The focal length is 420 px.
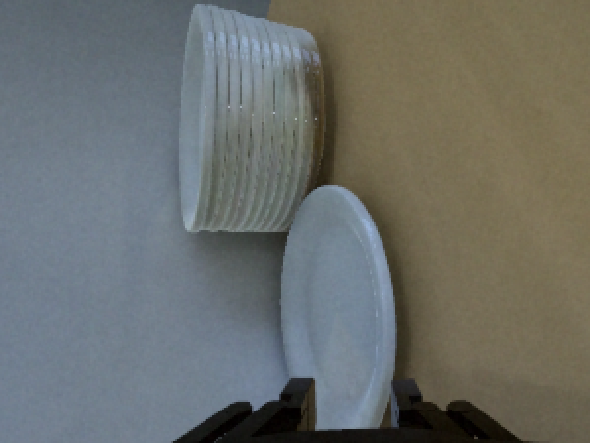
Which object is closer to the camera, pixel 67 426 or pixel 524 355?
pixel 524 355

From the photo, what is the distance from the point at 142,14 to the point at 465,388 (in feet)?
2.203

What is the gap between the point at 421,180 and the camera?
0.247 metres

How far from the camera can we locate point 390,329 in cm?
23.8

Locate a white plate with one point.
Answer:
(292, 97)

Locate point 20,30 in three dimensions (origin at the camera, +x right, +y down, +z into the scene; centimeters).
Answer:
(-31.9, -22.7, 57.7)

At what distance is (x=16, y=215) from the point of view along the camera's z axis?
432 millimetres

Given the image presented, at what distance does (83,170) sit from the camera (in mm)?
480

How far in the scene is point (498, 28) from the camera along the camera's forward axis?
0.630ft

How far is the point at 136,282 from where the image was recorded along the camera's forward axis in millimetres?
420

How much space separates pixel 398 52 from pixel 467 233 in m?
0.138

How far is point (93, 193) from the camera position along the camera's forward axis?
466 millimetres

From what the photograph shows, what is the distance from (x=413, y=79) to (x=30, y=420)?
0.360 meters

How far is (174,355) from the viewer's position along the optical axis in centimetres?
38.8

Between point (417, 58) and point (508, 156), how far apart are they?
103 mm

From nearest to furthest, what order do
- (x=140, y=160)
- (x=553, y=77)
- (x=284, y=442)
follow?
(x=284, y=442) → (x=553, y=77) → (x=140, y=160)

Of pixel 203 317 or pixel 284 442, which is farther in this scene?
pixel 203 317

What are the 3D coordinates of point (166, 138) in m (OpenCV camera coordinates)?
(-0.146, -0.097, 0.536)
